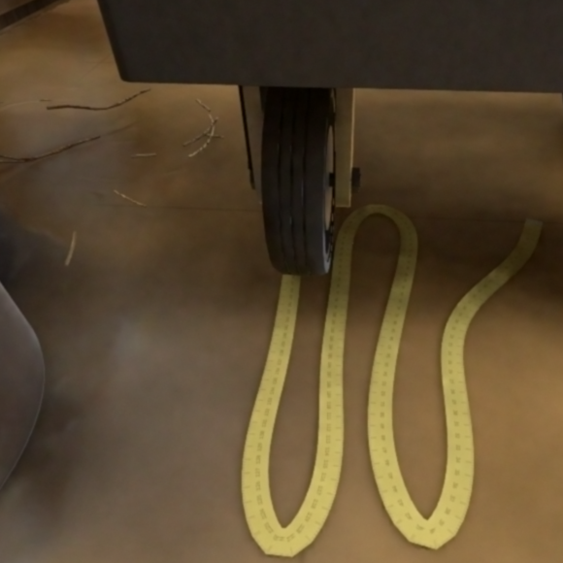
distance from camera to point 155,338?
Looking through the camera, point 155,338 is about 42.5 cm away.

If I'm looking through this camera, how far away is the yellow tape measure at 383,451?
Measured from the camera, the yellow tape measure at 383,451 is 31.5 cm away.

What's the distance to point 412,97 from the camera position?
From where the picture was taken, point 412,97 is about 81.7 cm away.

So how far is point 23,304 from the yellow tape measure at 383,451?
Measured in 3D, the distance from point 23,304 to the yellow tape measure at 383,451 is 36.5 cm.

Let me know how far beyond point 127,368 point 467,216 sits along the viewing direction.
The range offset of point 467,216 beyond point 127,368 is 13.8 cm.

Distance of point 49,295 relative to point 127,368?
The straight-line distance between point 127,368 and point 49,295 is 13.7 cm.

